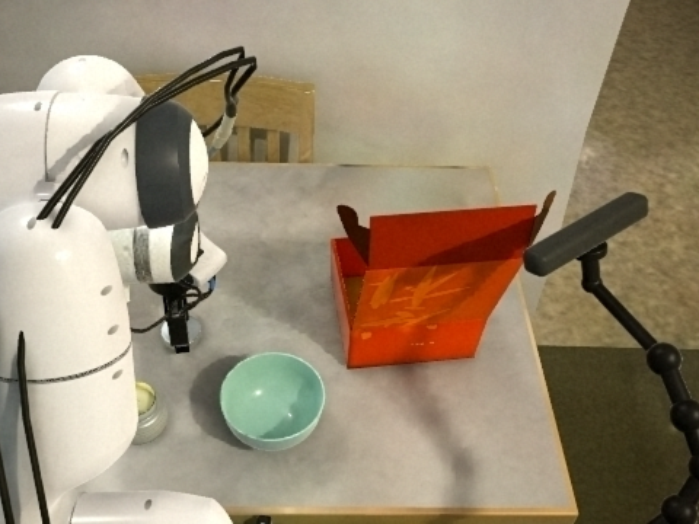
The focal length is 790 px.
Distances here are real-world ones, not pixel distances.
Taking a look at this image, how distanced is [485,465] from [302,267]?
472 mm

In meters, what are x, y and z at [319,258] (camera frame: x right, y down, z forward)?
(-0.054, -0.007, 1.410)

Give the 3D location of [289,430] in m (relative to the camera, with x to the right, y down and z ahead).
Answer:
(-0.089, 0.248, 1.156)

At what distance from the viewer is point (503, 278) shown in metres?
1.07

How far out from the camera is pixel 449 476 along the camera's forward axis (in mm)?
1126

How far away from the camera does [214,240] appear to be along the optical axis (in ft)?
4.68

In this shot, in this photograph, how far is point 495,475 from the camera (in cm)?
113.2

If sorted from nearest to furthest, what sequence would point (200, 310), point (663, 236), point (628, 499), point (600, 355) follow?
point (200, 310)
point (628, 499)
point (600, 355)
point (663, 236)

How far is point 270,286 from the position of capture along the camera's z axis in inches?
53.47

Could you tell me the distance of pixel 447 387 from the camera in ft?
4.04

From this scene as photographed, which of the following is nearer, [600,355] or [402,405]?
[402,405]

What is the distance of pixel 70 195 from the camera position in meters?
0.52

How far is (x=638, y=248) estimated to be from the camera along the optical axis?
2.56 metres

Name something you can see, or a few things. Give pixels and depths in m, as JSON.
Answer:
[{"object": "mint green bowl", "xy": [267, 421], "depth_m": 1.167}, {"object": "orange box", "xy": [393, 274], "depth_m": 1.014}]

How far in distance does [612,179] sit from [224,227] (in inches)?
70.50

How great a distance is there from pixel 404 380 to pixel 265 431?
0.766 feet

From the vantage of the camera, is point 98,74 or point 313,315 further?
point 313,315

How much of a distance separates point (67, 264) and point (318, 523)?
0.69 m
